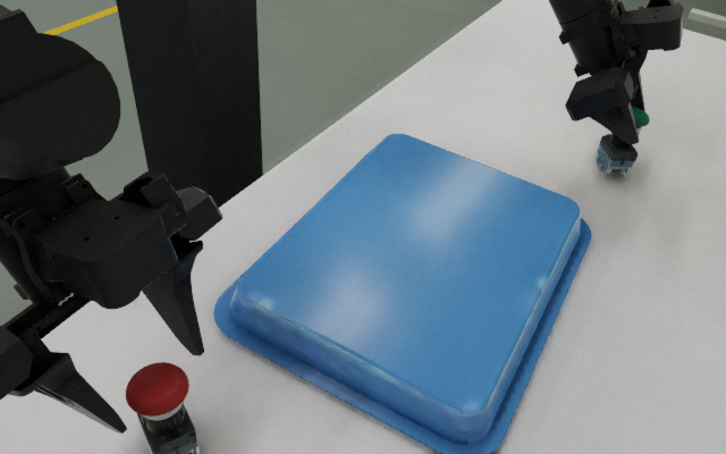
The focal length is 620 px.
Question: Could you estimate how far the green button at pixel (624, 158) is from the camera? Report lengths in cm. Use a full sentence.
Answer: The camera sees the green button at pixel (624, 158) at a depth of 73.3 centimetres.

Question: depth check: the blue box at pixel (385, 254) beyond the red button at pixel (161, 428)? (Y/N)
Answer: Y.

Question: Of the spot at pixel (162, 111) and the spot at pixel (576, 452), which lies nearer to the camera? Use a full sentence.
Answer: In the depth comparison of the spot at pixel (162, 111) and the spot at pixel (576, 452), the closer one is the spot at pixel (576, 452).

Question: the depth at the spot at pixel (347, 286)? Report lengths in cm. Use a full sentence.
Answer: The picture puts the spot at pixel (347, 286) at a depth of 53.7 centimetres.

